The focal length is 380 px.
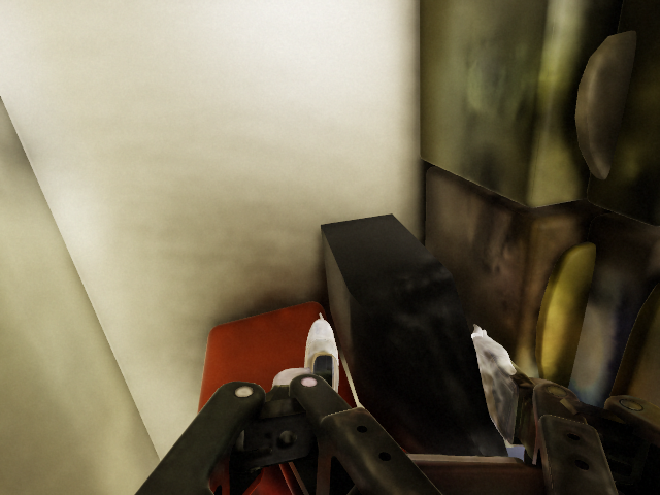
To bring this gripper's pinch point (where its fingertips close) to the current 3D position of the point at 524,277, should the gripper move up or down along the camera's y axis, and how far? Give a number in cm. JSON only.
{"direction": "up", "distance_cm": 2.9}

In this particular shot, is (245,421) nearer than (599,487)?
No

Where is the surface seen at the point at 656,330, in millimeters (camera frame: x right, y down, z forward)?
(99, 25, 116)

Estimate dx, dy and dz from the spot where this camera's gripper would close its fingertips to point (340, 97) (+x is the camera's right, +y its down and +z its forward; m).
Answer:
(-0.024, -0.120, 0.022)

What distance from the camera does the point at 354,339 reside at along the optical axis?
0.164m

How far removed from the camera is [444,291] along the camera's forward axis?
0.156 meters

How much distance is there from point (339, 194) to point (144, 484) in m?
0.170

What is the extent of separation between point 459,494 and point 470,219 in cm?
13.0

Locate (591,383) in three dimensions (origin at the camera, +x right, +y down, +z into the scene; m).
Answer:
(0.104, 0.054, 0.152)

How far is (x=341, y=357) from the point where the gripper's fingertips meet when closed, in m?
0.101

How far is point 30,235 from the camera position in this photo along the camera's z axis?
0.173m

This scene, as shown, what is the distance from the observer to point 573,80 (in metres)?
0.118

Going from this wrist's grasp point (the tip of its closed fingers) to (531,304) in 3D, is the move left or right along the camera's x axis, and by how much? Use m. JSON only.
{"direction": "right", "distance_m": 0.051}

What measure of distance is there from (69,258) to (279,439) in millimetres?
166

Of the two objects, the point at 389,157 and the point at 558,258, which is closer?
the point at 558,258

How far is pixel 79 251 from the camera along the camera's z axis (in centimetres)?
20.3

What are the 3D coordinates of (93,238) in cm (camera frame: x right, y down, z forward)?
(-12.5, -0.5, 20.2)

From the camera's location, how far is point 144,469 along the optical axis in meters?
0.246

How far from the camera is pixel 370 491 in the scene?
72 millimetres

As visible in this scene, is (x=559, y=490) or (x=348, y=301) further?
(x=348, y=301)

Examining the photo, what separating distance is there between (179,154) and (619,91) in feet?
0.594

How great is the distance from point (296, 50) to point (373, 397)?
0.168m

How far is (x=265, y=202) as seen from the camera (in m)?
0.213

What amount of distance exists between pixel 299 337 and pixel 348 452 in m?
0.129

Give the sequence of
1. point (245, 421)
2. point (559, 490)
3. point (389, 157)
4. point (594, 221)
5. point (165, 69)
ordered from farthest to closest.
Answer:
point (389, 157) > point (165, 69) > point (594, 221) > point (245, 421) > point (559, 490)

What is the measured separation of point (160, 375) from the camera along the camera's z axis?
0.244m

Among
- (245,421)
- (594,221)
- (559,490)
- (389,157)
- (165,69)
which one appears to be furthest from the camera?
(389,157)
